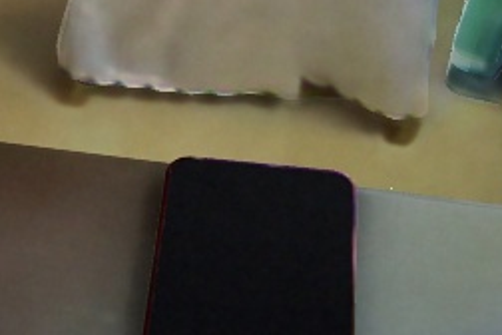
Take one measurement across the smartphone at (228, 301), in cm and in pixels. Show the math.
Physical span ≈ 9.0 cm
Edges: (147, 294), (356, 312)
Span in the image = √((356 - 147)² + (312 - 294)²) = 210 px
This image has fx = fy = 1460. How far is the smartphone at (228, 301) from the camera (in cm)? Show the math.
Depth = focal length · physical span / span in the image = 1460 · 9.0 / 210 = 62.6 cm
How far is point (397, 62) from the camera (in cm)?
184.7
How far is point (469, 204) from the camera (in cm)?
71.8
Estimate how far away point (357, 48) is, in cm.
183.6
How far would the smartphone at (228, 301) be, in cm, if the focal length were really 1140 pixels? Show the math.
Depth = focal length · physical span / span in the image = 1140 · 9.0 / 210 = 48.9 cm
